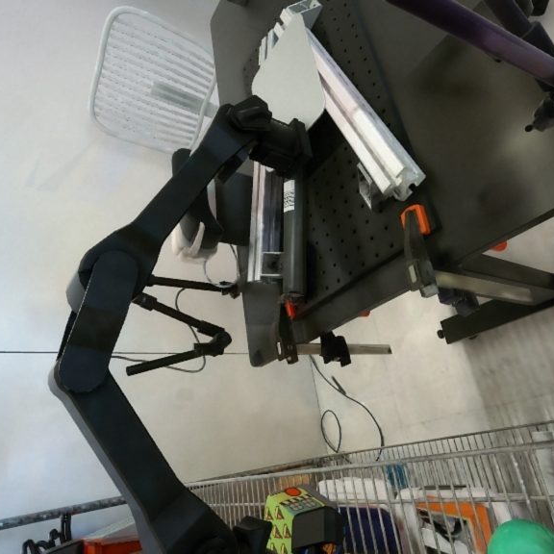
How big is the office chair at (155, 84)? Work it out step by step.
Physical size: about 47.1 cm
Endpoints: (138, 145), (173, 26)
Size in the image = sqrt((173 - 138)^2 + (145 - 26)^2) = 124 px
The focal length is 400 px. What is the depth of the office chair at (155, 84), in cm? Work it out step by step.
Distance from the camera = focal length * physical size / size in the image = 400 * 47.1 / 124 = 151.9 cm
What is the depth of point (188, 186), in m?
0.451
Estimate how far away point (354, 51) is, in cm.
60.0
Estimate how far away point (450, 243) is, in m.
0.445
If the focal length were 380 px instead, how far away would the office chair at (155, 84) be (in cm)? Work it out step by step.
Distance from the camera = focal length * physical size / size in the image = 380 * 47.1 / 124 = 144.3 cm
